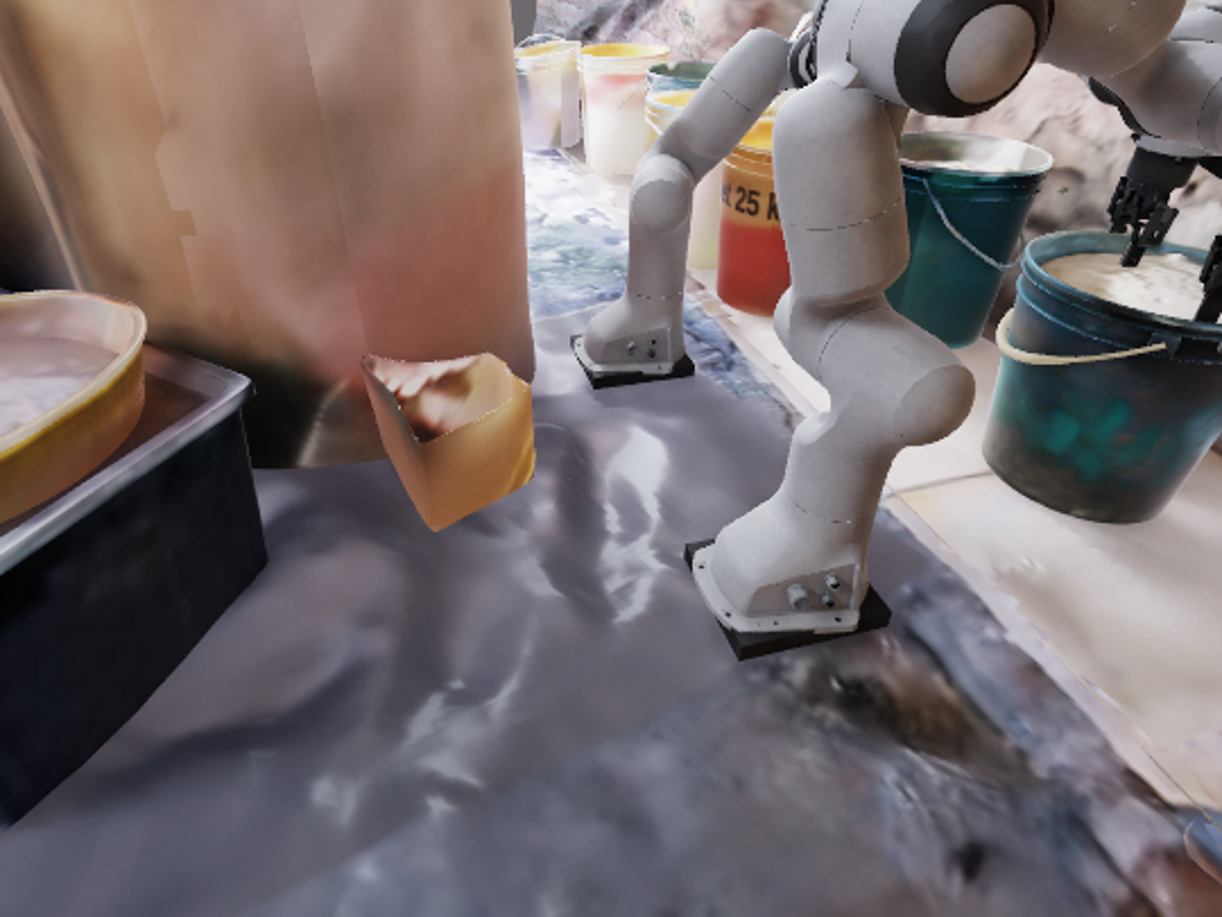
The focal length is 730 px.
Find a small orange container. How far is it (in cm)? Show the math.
Pixel: (449, 422)
Edge pixels: (384, 447), (531, 403)
Apparent size = sqrt((531 - 384)**2 + (447 - 403)**2) = 153 px
Physical size ~ 23.5 cm
Depth = focal length * physical size / apparent size = 730 * 23.5 / 153 = 112.1 cm
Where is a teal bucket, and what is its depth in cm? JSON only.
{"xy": [1071, 381], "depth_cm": 99.4}
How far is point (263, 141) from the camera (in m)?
0.93
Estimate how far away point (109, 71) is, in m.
0.86
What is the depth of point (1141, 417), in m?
0.96
